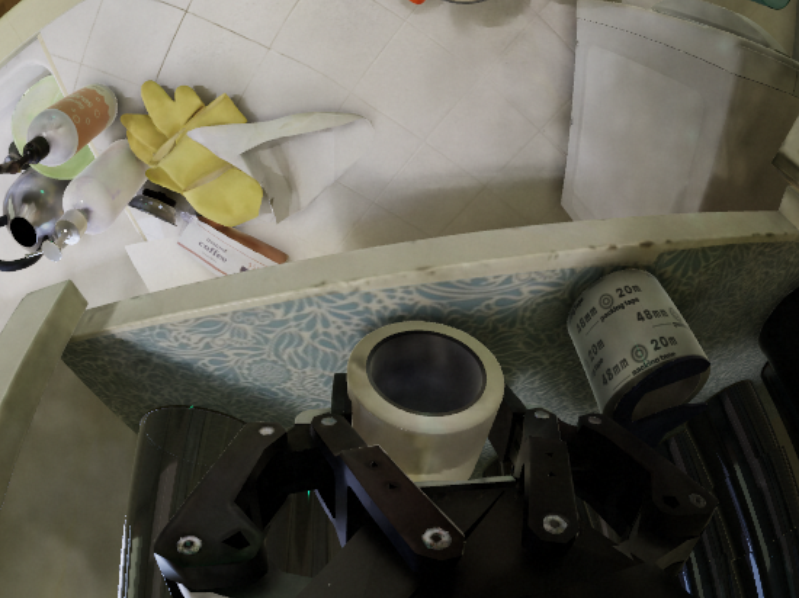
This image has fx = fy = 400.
Query: gripper pushed 43 centimetres where it points... still short of the soap bottle seen at (58, 121)?
Options: Yes | No
Result: No
Query: Range to the white soap dispenser seen at (87, 189)?
Options: 35 centimetres | 60 centimetres
Result: 35 centimetres
Query: Is the yellow rubber gloves seen at (175, 151) within a radius of 20 centimetres around the gripper fingertips?
Options: Yes | No
Result: No
Query: Is the paper towel seen at (286, 144) less than 20 centimetres away from the gripper tips or not?
Options: Yes | No
Result: No
Query: The soap bottle seen at (58, 121), left of the hand or right of it?
Options: right | left
Result: left
